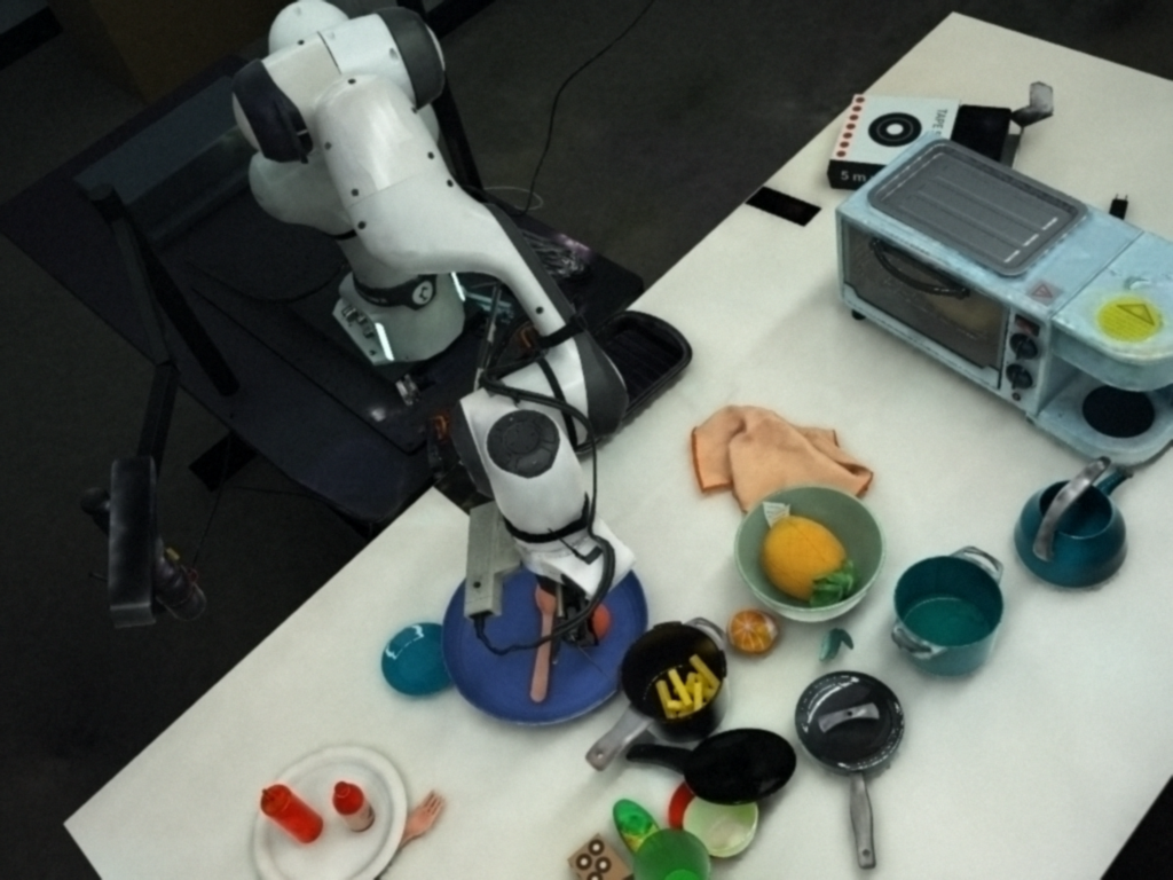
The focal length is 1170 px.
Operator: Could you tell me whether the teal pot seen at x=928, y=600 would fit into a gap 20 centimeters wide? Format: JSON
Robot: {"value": true}
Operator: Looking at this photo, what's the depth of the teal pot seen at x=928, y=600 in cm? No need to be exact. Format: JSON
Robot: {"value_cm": 134}
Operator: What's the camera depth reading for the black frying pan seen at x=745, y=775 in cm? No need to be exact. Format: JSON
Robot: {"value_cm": 123}
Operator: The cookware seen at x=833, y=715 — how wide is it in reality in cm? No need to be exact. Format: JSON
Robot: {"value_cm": 11}
